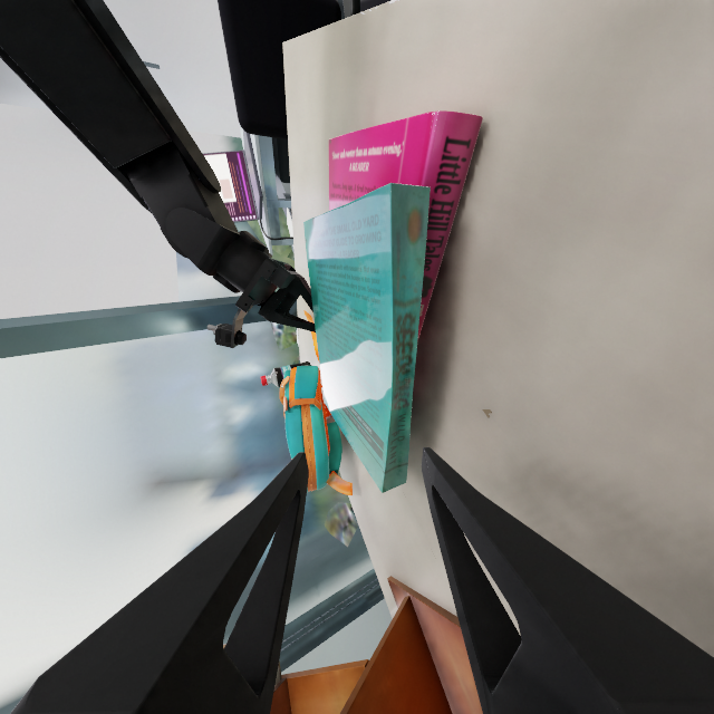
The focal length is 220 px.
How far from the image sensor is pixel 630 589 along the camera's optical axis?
107 millimetres

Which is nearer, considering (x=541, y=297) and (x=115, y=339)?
(x=541, y=297)

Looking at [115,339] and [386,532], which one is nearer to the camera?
[386,532]

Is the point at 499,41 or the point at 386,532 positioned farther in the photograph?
the point at 386,532

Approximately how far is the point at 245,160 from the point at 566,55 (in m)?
1.556

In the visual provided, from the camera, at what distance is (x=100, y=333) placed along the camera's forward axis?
118.1 centimetres

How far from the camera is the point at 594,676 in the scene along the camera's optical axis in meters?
0.030

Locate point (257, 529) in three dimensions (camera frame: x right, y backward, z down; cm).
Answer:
(-2.6, -5.9, 4.5)

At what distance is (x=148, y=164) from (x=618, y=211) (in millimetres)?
359

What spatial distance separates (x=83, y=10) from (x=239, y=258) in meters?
0.172

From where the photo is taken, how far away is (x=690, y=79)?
0.068 meters

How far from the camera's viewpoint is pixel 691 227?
73mm

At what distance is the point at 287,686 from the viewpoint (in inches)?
10.68

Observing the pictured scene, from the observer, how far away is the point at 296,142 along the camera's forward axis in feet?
1.331

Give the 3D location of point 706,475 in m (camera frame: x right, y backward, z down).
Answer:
(0.125, -0.080, 0.043)

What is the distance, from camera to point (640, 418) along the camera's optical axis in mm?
92

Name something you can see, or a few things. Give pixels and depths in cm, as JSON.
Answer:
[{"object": "teal book", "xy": [372, 404], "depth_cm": 20.2}]

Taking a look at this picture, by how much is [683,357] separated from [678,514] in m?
0.063
